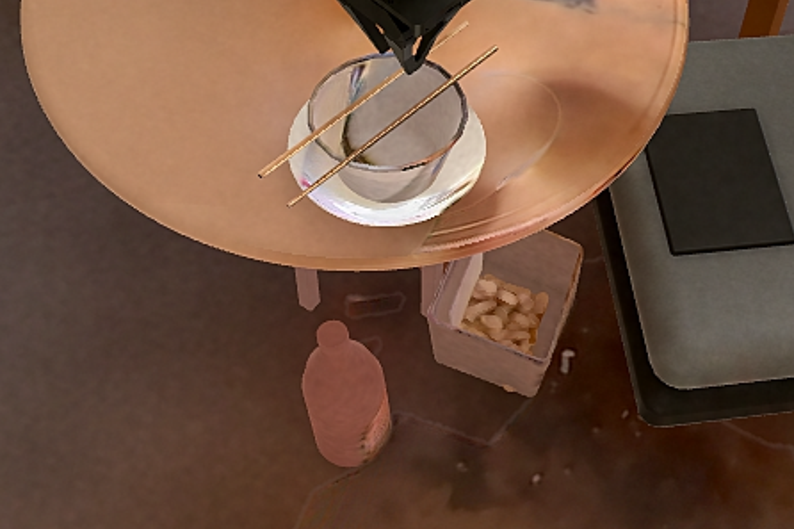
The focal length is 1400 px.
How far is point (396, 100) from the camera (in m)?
1.234
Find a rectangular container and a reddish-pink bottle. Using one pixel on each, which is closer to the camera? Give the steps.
Rectangular container: pixel (547, 271), depth ≈ 175.5 cm
Reddish-pink bottle: pixel (362, 410), depth ≈ 152.6 cm
Comparison: 152.6 < 175.5
Closer: reddish-pink bottle
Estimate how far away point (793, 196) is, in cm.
163.8
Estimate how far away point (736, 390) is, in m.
1.589
